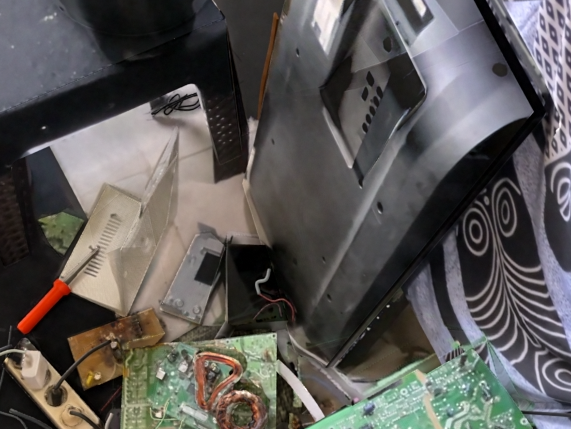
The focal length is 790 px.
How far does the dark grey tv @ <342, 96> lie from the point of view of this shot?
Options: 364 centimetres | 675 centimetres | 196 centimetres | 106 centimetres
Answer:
106 centimetres
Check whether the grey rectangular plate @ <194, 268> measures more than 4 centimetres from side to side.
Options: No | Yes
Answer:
Yes
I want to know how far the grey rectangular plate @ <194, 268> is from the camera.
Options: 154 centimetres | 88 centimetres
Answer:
154 centimetres
